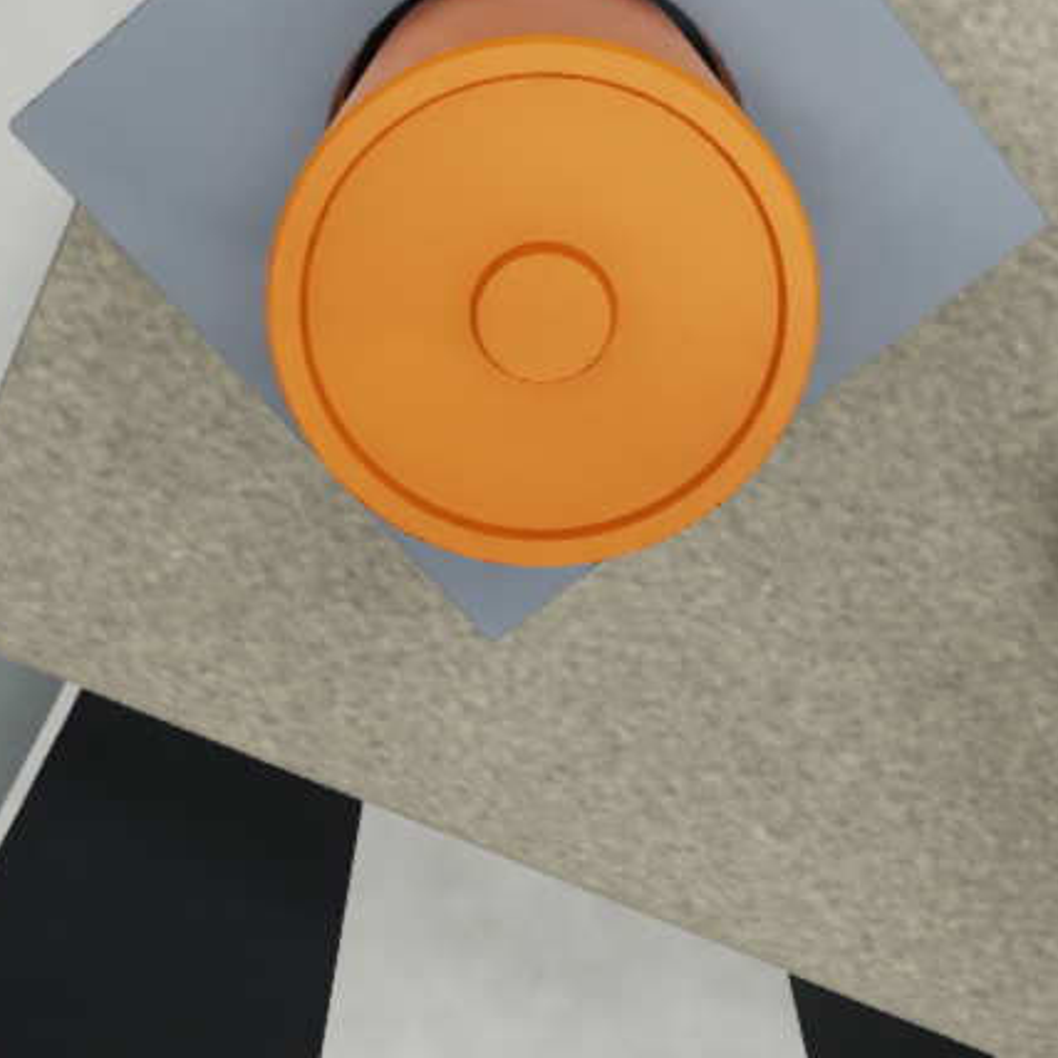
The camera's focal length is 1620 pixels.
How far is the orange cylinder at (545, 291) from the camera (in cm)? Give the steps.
Real span ≈ 4.9 cm
Edges: (349, 95), (740, 486)
Apparent span = √((740 - 349)² + (486 - 95)²) = 553 px
Depth = focal length × real span / apparent span = 1620 × 4.9 / 553 = 14.4 cm
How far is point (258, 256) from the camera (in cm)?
20.1
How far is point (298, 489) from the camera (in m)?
0.297
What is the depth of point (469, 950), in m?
1.168
